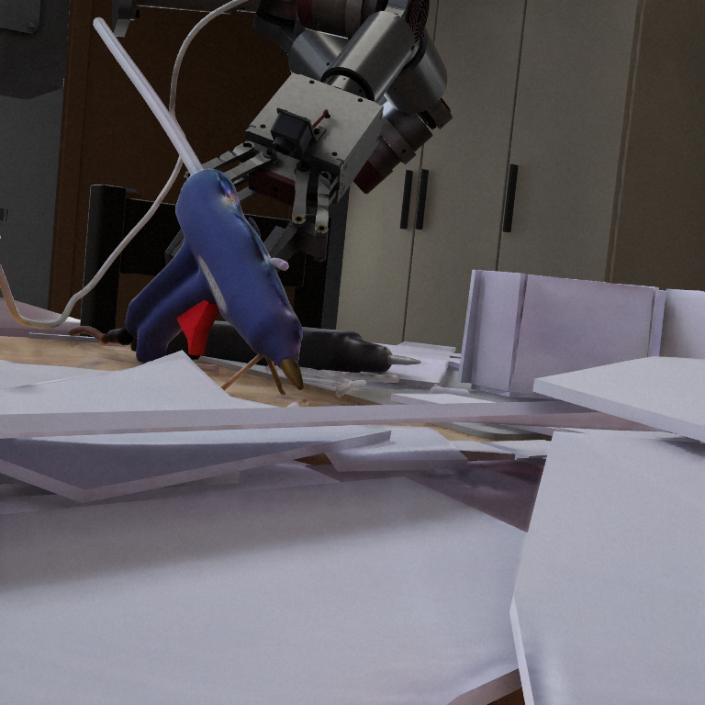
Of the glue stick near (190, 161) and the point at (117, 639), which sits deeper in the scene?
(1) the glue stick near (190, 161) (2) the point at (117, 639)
(1)
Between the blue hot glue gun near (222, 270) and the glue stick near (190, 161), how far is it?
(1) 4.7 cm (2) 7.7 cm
(2)
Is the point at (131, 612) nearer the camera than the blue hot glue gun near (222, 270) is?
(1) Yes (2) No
(1)
